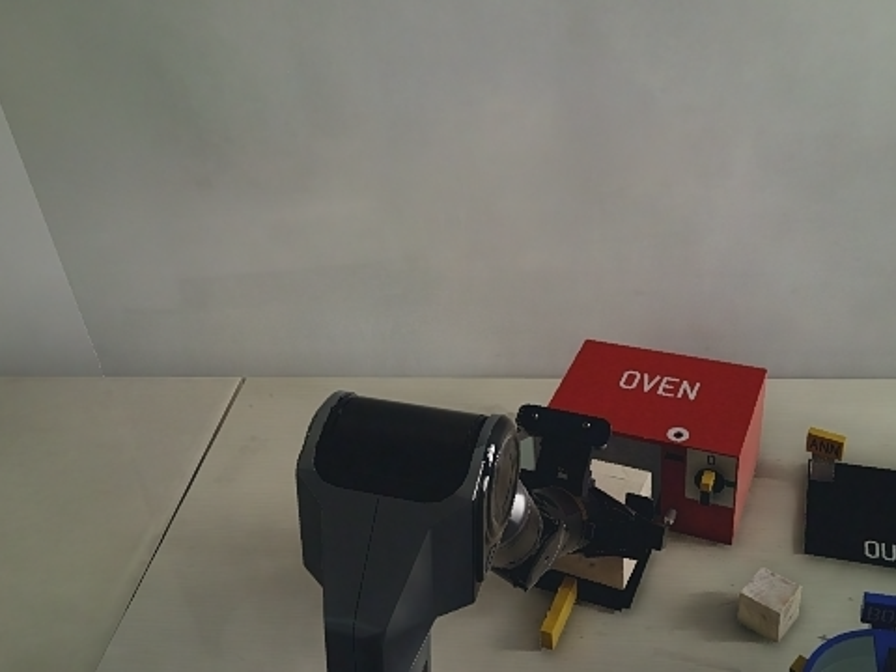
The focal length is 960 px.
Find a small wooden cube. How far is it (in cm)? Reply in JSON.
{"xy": [775, 600], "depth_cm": 84.7}
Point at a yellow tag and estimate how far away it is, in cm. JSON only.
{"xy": [833, 445], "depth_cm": 97.8}
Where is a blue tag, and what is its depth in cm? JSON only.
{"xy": [893, 611], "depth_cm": 74.5}
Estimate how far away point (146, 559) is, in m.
1.042
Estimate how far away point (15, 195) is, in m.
1.182
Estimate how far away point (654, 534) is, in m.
0.801
